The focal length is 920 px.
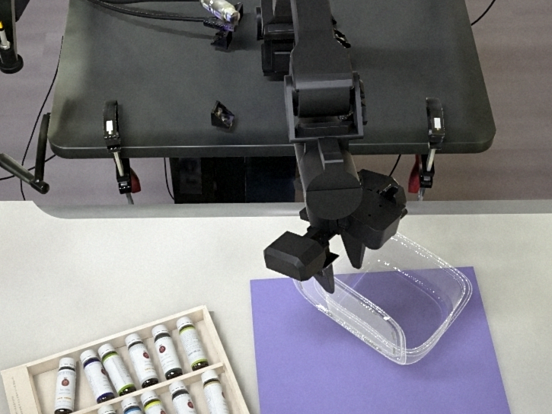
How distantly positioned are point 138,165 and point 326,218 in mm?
1539

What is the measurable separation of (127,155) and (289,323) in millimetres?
372

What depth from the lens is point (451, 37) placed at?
1.573 meters

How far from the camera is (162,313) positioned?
4.255 feet

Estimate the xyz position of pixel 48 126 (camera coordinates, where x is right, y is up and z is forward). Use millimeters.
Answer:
(-370, 130, 1495)

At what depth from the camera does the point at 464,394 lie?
1.219m

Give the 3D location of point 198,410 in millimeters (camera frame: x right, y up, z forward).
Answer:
(-101, -265, 1205)

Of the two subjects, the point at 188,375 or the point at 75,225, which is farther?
the point at 75,225

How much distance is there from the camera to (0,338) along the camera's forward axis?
4.172ft

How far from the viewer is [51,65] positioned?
8.657 feet

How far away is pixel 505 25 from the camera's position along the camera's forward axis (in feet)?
9.015

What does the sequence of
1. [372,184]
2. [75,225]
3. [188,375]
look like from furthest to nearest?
[75,225] → [188,375] → [372,184]

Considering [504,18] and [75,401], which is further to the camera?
[504,18]

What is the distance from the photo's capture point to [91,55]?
153.2cm

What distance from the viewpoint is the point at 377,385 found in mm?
1227

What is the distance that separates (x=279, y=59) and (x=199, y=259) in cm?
34.2

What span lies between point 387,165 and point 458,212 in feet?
3.312

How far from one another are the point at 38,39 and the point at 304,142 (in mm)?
1955

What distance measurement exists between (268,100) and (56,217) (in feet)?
1.240

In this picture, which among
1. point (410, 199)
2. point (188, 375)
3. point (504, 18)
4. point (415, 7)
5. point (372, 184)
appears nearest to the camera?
point (372, 184)

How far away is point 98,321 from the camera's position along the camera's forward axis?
1.288 metres

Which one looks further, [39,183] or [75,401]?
[39,183]

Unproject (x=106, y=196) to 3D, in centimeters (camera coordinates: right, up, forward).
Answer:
(-43.2, 2.6, 234.5)
